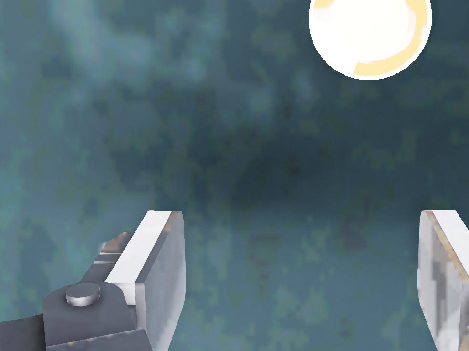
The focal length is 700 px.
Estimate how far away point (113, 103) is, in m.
0.177
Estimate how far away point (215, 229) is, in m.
0.185
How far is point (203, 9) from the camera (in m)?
0.172
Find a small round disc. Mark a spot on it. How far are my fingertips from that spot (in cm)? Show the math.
Where the fingertips would meet: at (302, 257), depth ≈ 15.1 cm
Small round disc: at (348, 31), depth ≈ 16.7 cm
Ahead = object depth - fingertip depth = 16.7 - 15.1 = 1.6 cm
Right of the fingertips ≈ 1.1 cm
Down from the fingertips ≈ -5.1 cm
Total distance = sqrt(ahead^2 + right^2 + down^2) = sqrt(1.6^2 + 1.1^2 + (-5.1)^2) = 5.5 cm
